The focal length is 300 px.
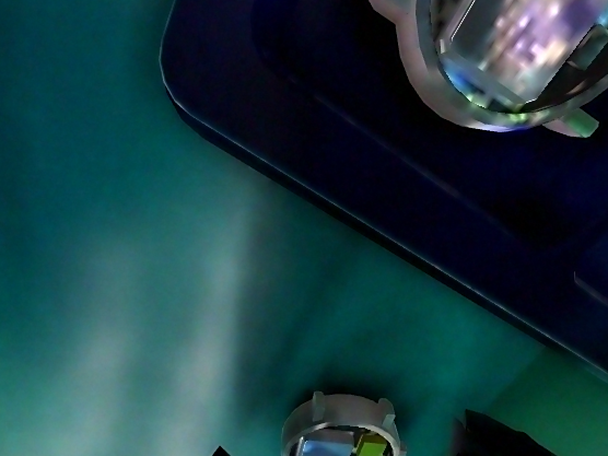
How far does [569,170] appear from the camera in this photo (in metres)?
0.059

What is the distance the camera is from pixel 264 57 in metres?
0.044

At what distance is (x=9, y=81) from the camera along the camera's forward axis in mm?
59

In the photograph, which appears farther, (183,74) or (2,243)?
(2,243)

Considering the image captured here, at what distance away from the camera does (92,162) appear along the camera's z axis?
64mm

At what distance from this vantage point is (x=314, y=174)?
0.049 meters

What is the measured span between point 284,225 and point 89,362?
0.072 meters

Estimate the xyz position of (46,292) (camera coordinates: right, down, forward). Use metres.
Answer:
(-0.065, 0.017, 0.076)

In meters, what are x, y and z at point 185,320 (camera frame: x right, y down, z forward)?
(-0.032, 0.025, 0.079)

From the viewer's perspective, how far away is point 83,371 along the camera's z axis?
8.6 centimetres

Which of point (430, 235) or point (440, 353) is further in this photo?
point (440, 353)

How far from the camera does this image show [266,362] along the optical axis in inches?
3.31

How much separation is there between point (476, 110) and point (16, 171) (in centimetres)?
8.7

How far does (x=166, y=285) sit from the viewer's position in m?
0.075

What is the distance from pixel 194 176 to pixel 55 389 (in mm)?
84

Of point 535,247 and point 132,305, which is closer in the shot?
point 535,247

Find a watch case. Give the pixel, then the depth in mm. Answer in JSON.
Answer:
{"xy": [362, 443], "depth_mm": 84}

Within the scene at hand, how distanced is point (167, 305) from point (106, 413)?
5.2 cm
